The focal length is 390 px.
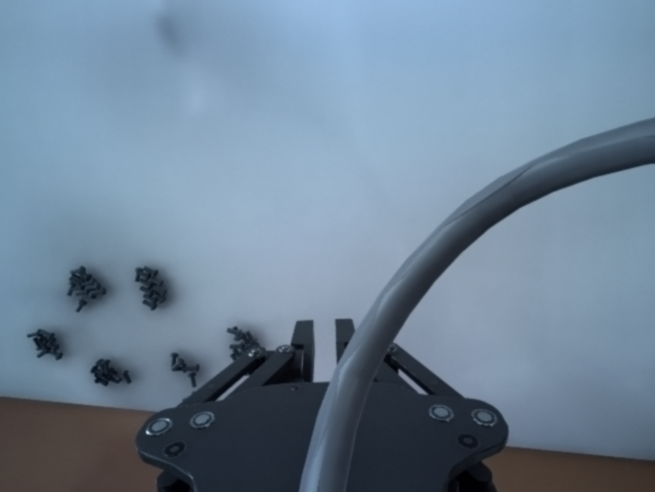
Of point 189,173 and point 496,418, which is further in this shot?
point 189,173

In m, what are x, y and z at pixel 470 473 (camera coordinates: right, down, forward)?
(0.037, 0.059, 0.102)

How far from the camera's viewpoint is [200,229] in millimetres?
248

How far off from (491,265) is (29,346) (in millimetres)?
316

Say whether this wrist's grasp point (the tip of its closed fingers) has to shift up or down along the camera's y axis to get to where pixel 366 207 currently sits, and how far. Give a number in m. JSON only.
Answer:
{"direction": "up", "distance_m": 0.060}

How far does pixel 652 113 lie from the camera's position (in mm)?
205

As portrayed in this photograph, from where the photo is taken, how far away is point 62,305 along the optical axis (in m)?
0.268

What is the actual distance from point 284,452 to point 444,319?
0.540 feet

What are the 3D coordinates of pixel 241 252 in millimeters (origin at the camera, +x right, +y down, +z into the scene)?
(-55, 4, 245)

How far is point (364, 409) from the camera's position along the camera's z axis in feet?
0.328

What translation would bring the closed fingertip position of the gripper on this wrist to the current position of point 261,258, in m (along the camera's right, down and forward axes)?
(-0.040, -0.029, 0.077)

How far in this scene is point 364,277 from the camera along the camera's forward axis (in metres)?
0.236

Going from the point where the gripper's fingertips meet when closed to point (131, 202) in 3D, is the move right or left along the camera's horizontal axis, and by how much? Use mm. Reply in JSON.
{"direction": "left", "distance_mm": 126}

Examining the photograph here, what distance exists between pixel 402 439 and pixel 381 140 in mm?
173

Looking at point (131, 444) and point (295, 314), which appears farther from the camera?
point (131, 444)

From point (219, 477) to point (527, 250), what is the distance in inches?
7.89

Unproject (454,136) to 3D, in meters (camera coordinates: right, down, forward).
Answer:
(0.072, -0.062, 0.220)

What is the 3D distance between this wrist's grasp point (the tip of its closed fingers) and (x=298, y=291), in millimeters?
78

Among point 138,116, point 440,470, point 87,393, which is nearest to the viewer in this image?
point 440,470

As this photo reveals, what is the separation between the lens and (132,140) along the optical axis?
0.248m

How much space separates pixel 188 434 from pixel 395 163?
7.01 inches

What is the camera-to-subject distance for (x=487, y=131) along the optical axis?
0.714 feet

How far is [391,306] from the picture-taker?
0.030m

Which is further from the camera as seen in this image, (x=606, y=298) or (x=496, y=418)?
(x=606, y=298)

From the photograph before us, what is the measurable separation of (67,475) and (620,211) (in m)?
0.405

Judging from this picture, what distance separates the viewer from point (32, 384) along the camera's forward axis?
0.911 feet

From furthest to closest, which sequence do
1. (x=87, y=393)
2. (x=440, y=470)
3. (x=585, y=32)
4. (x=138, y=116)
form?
(x=87, y=393)
(x=138, y=116)
(x=585, y=32)
(x=440, y=470)
